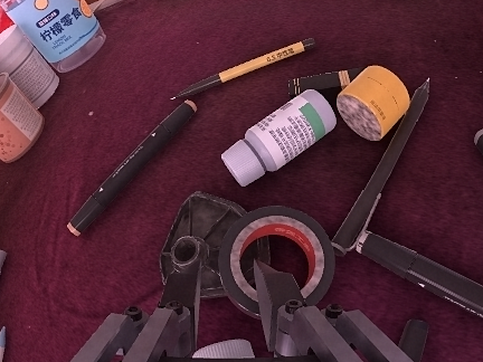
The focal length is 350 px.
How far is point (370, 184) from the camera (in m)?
0.197
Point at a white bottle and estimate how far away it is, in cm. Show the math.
Position in the image: (303, 126)
Endpoints: (277, 109), (305, 149)
Span in pixels = √((305 - 277)² + (149 - 109)²) = 49 px
Actual span ≈ 3.2 cm
Distance from the camera = focal length × actual span / span in pixels = 350 × 3.2 / 49 = 22.9 cm
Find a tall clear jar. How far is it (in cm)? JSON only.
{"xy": [77, 30], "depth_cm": 44.1}
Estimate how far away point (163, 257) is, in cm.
22.2
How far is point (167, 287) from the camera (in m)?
0.126
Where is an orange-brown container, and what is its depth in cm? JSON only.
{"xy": [6, 116], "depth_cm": 35.6}
